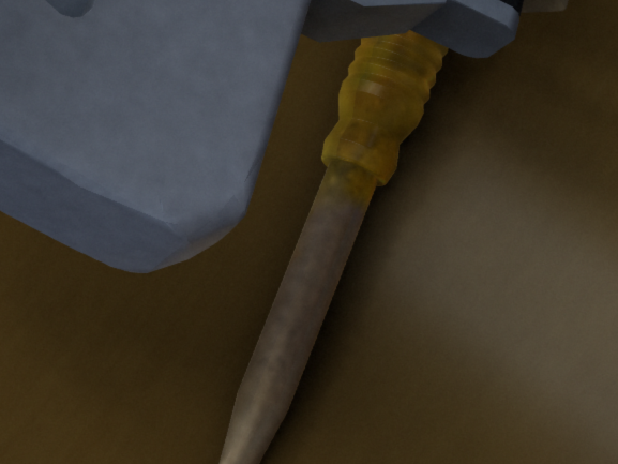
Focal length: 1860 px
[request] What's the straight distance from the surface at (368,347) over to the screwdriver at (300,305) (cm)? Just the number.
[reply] 1.9
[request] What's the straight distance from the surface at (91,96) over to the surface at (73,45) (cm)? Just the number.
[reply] 1.0
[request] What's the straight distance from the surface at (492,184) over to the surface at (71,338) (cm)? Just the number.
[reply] 12.3
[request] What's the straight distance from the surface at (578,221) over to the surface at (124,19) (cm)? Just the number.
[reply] 14.3
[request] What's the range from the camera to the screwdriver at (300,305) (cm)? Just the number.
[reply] 44.2
